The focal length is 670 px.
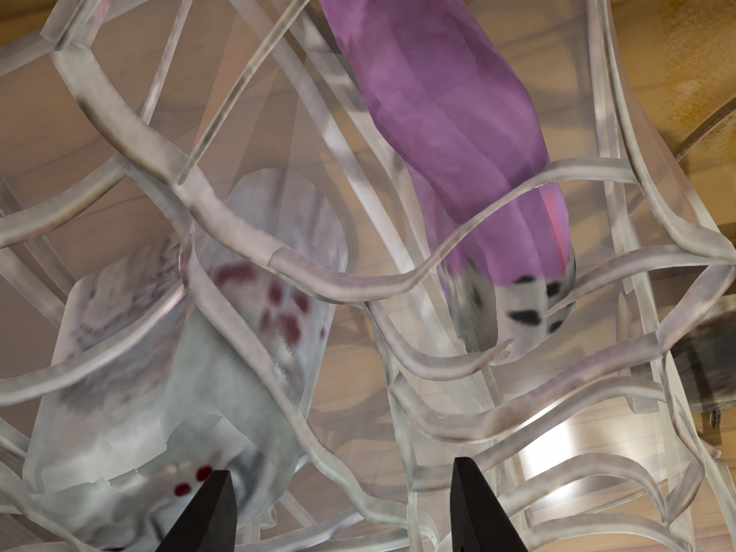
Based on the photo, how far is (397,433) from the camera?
187 mm

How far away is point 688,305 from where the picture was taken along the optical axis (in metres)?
0.149

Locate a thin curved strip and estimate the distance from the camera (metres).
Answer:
(708, 131), 0.209 metres

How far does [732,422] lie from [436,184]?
0.782ft

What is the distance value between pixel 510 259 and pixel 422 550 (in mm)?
115

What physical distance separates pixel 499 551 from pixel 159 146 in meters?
0.093

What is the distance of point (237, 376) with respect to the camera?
0.558ft

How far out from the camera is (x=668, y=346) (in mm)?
150

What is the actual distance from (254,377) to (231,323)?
0.018 metres

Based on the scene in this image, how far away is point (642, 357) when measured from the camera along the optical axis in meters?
0.153

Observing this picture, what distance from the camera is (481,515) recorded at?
4.16 inches

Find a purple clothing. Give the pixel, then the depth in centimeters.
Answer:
(470, 91), 12.1 centimeters

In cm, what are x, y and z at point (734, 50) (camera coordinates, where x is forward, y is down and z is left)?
(19.5, -6.5, -10.6)

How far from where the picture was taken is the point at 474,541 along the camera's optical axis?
10.2 cm

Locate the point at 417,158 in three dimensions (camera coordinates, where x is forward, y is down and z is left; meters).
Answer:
(0.128, -0.022, -0.009)

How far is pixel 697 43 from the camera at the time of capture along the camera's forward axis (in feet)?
0.636

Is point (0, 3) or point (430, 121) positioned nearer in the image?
point (430, 121)

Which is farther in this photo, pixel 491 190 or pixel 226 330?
pixel 226 330

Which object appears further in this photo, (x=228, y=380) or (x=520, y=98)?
(x=228, y=380)
